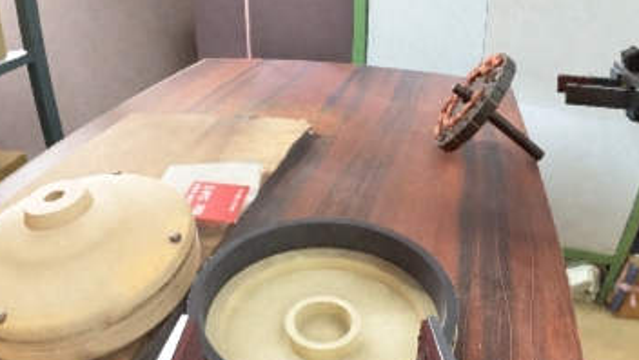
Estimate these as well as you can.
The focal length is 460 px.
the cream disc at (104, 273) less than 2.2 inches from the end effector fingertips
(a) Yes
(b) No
b
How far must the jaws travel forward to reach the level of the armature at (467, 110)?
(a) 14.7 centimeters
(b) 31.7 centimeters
b
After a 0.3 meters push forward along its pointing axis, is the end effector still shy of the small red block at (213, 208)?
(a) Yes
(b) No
b
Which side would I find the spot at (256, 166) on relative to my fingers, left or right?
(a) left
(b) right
a
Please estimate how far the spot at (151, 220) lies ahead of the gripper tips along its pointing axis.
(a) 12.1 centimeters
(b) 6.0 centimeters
a
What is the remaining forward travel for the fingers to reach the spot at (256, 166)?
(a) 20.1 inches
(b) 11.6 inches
b
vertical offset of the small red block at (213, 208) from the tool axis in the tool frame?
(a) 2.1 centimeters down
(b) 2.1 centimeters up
a
